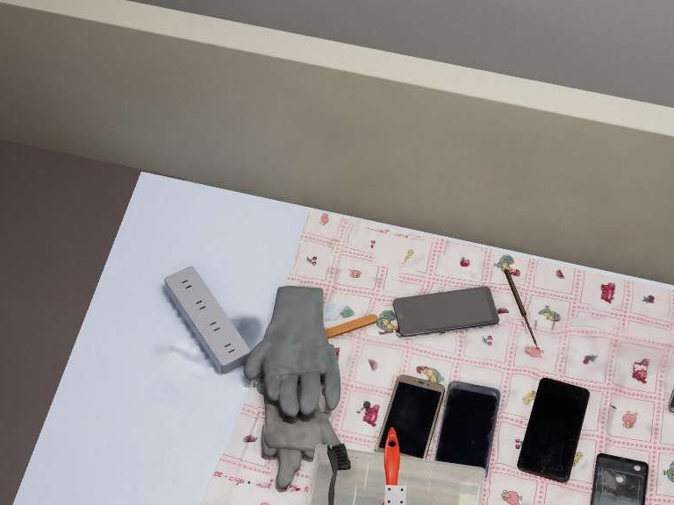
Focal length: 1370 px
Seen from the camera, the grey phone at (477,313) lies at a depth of 7.0ft.
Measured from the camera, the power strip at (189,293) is 7.0ft away.
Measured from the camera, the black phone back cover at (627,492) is 6.4ft away.
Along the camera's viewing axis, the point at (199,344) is 6.9ft out.
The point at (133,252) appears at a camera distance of 7.2ft.
